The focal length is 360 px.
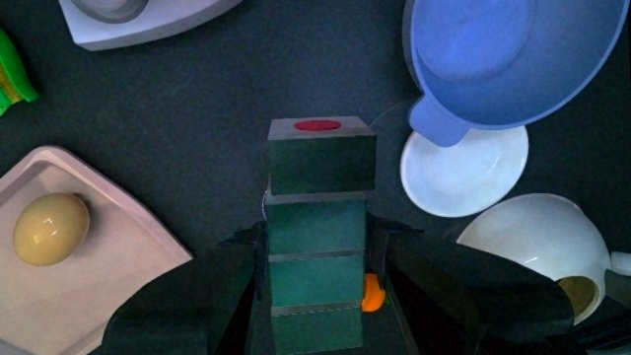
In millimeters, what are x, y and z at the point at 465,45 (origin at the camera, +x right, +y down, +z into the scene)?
(104, -91, 248)

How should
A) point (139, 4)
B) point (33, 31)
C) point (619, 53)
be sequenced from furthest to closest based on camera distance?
point (619, 53) → point (33, 31) → point (139, 4)

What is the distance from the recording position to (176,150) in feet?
0.879

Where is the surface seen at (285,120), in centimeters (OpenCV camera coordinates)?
(-1.2, -2.3, 14.7)

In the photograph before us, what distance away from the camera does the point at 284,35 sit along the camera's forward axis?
239 millimetres

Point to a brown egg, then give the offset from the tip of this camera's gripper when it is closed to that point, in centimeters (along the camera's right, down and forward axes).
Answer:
(37, 224), offset (-18.4, 1.2, 9.2)

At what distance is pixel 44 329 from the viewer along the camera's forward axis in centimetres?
32.9

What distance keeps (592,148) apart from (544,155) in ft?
0.129

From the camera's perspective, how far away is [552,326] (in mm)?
72

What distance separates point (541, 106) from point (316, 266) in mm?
183

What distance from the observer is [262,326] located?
352mm

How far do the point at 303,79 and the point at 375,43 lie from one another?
0.055 meters

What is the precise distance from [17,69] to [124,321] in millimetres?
225

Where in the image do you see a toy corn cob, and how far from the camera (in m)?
(11,60), 0.212 m

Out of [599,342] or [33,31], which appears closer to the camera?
[33,31]

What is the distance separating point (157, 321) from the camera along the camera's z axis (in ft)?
0.224

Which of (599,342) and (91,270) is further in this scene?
(599,342)

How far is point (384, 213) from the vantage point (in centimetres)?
30.6

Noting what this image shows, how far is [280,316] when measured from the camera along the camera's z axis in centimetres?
13.9
